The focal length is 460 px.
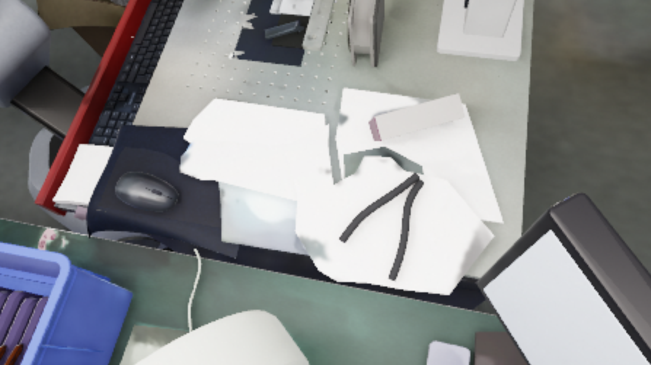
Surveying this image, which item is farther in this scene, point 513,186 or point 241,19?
point 241,19

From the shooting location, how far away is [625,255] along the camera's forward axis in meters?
0.30

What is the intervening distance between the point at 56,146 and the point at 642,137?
1.87m

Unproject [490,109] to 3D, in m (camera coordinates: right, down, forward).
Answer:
(0.271, -0.120, 0.754)

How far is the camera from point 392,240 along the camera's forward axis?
66.7 centimetres

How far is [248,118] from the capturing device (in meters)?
0.78

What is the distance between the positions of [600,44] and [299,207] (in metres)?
1.54

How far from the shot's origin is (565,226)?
12.22 inches

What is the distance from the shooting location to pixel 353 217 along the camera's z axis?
0.69 metres

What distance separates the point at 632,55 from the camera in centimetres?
164.5

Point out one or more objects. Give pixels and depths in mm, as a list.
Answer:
- red edged keyboard tray (77, 128): 890 mm
- black mouse (150, 198): 725 mm
- dark flat sheet (319, 2): 869 mm

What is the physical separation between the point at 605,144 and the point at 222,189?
1.36m

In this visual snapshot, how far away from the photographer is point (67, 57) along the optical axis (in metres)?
1.94

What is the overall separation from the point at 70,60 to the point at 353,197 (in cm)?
171.5

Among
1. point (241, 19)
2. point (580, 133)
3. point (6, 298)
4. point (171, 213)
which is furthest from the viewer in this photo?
point (580, 133)

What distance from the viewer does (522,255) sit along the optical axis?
1.274 feet

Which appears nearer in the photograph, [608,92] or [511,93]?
[511,93]

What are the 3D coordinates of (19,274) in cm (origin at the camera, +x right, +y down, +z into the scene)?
(-49.2, 14.8, 76.7)
